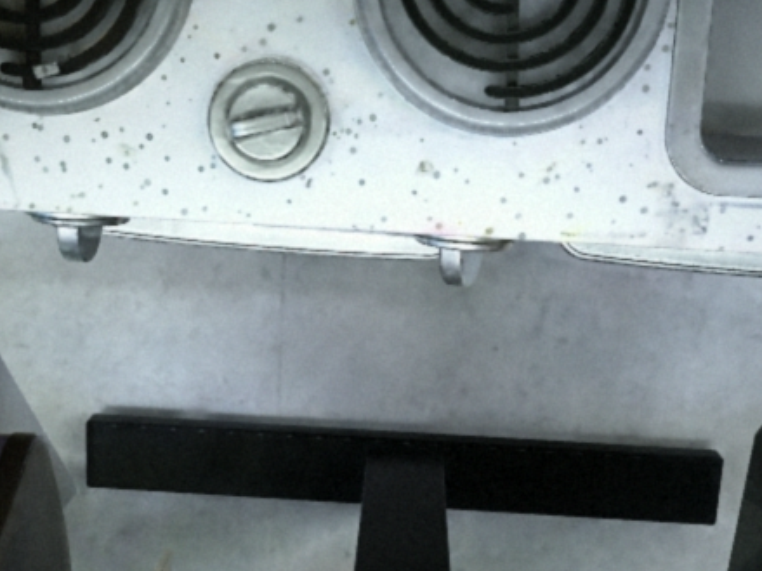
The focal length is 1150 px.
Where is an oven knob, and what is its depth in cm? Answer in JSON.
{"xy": [70, 240], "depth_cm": 55.6}
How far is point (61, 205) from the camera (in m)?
0.519
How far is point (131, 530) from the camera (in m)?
1.167
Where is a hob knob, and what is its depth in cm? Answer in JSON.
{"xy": [257, 127], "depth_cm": 48.5}
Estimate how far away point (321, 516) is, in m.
1.155
